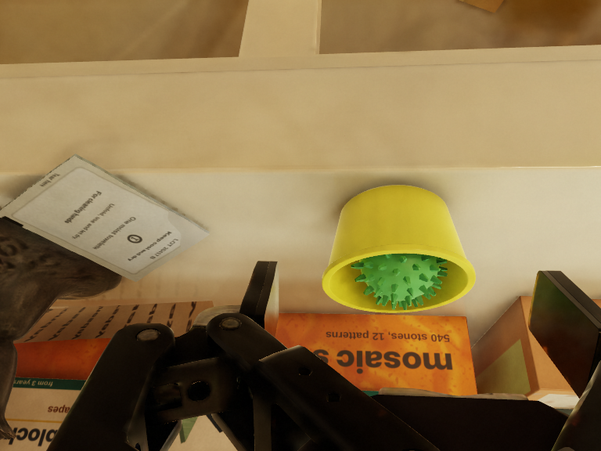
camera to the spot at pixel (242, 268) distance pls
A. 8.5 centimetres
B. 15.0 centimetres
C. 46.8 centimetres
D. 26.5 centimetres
D
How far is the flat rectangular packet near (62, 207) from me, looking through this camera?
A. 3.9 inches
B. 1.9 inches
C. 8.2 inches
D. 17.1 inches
C
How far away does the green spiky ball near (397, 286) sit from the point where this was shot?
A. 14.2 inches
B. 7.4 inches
B
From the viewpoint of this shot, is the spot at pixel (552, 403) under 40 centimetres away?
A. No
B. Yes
B
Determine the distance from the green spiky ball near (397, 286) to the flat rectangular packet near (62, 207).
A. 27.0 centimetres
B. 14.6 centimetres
B
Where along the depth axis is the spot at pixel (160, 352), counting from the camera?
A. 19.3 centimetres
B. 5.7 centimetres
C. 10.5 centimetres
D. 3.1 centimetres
C
